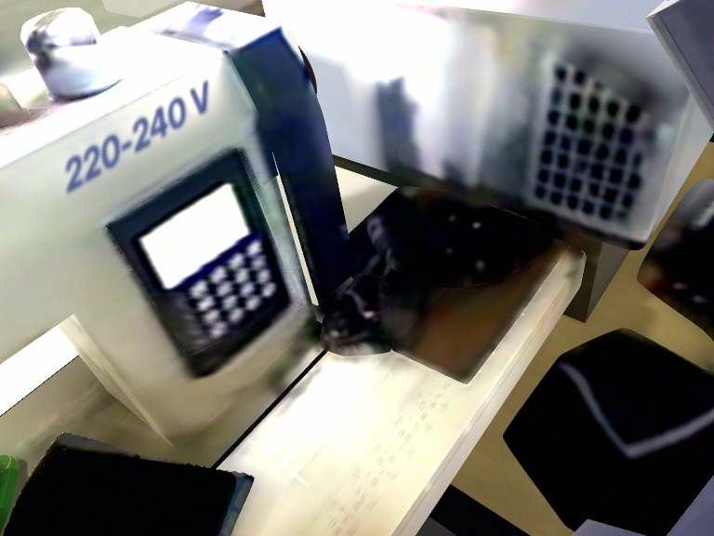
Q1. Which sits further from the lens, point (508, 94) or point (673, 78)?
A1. point (508, 94)

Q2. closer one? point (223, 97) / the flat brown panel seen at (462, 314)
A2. point (223, 97)

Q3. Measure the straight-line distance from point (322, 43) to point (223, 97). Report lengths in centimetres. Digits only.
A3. 28.8

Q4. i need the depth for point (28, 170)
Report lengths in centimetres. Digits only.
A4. 26.4

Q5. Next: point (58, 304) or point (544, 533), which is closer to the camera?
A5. point (58, 304)

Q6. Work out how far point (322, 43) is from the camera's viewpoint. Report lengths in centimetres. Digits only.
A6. 57.8

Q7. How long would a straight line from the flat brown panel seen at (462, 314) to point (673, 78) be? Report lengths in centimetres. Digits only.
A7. 23.0

